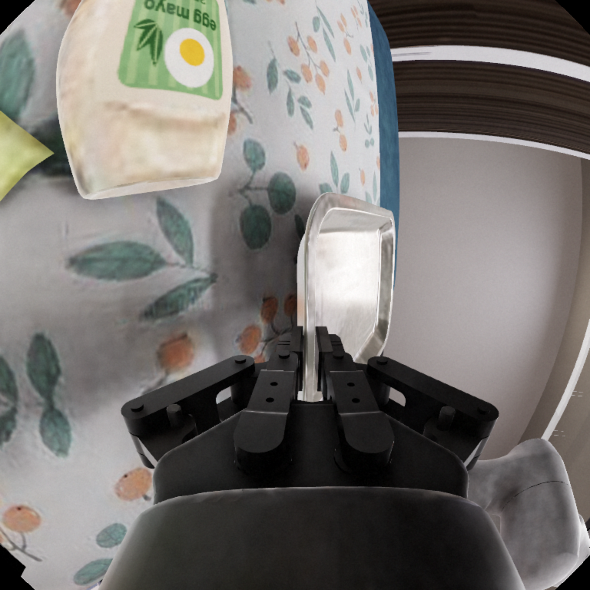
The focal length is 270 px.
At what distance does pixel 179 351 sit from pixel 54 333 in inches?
2.61

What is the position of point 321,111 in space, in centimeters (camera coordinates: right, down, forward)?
(2.5, -17.5, 21.8)

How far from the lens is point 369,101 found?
1.107 ft

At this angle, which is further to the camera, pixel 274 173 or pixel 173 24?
pixel 274 173

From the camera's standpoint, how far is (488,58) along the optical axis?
0.45 meters

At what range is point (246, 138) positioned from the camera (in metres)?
0.15

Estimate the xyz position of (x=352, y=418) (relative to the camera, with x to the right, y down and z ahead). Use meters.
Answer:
(0.015, 0.032, 0.063)

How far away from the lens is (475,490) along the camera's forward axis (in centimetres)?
20.3

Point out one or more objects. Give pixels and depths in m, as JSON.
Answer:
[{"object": "mayonnaise bottle", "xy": [177, 62], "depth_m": 0.056}]

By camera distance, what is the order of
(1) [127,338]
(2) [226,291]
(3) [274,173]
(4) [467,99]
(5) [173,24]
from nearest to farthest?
(5) [173,24] → (1) [127,338] → (2) [226,291] → (3) [274,173] → (4) [467,99]

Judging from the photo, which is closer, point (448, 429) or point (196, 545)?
point (196, 545)

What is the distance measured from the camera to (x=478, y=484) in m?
0.21

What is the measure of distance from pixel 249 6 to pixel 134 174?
0.589ft

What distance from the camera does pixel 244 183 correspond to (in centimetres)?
15.3

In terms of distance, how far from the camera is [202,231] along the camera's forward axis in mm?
133

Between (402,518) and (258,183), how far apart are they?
0.18 meters

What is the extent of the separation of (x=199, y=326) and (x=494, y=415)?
140 millimetres

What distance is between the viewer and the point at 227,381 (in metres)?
0.10
